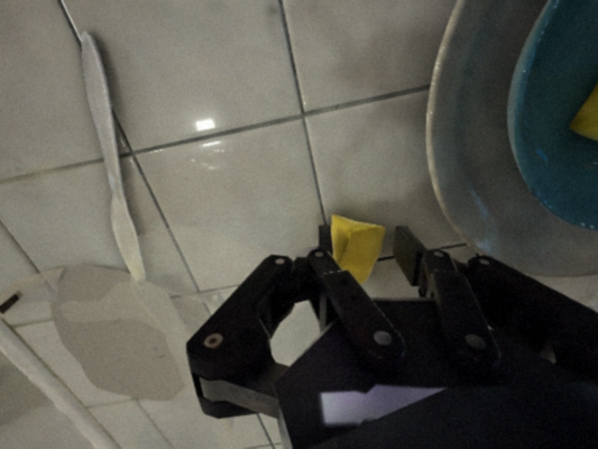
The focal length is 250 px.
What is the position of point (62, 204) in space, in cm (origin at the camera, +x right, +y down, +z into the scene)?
(-15.9, -1.4, 18.5)

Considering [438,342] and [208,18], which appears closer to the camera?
[438,342]

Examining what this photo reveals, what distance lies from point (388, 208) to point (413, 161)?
1.38 inches

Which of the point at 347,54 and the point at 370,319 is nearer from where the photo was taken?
the point at 370,319

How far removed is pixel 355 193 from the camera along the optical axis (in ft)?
0.56

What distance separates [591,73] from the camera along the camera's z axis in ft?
0.42

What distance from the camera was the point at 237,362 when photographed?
72 mm

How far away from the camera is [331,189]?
172 millimetres

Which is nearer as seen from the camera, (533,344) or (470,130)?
(533,344)

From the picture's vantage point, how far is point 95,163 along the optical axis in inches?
6.81

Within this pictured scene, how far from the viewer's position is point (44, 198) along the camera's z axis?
0.601 feet

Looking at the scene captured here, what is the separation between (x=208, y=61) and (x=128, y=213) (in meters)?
0.11

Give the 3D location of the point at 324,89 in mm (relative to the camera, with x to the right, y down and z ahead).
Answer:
(16, -80, 148)

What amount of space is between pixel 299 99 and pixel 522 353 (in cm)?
15.4

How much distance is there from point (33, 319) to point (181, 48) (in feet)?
0.82

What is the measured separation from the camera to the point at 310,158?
0.17 meters

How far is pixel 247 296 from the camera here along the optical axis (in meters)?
0.09
